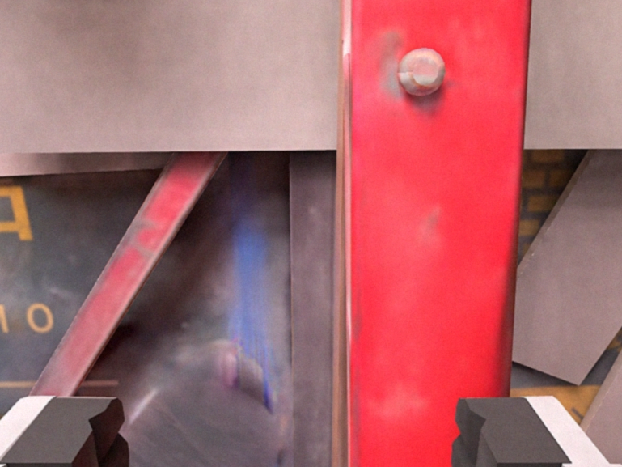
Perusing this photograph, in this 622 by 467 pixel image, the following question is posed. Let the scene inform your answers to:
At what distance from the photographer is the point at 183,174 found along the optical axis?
1.097 feet

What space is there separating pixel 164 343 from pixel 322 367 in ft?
0.446

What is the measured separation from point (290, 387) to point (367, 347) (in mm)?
337

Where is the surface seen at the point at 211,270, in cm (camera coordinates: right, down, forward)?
(-8.0, 3.0, 39.7)

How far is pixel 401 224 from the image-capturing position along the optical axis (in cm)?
10.6

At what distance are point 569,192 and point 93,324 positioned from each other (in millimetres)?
364

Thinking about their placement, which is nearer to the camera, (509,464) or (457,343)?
(509,464)

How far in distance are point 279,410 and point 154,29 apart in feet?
1.034

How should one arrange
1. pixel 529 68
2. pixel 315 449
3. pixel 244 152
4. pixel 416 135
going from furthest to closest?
pixel 315 449
pixel 244 152
pixel 529 68
pixel 416 135

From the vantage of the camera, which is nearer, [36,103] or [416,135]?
[416,135]

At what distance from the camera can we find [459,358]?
11.0 centimetres

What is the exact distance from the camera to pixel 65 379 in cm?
38.3

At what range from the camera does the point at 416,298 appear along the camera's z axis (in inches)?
4.26

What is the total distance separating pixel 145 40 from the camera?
30.0 centimetres

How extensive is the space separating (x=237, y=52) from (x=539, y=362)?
337 millimetres

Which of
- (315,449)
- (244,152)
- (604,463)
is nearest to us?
(604,463)

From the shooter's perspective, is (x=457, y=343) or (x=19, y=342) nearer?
(x=457, y=343)

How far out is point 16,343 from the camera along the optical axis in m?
0.412

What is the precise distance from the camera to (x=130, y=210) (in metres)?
0.379

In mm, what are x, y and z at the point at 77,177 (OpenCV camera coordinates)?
(-175, -42, 373)

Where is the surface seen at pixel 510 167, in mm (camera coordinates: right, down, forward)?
(42, -14, 105)

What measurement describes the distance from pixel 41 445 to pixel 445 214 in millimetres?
83

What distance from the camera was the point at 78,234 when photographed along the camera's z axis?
0.386 m
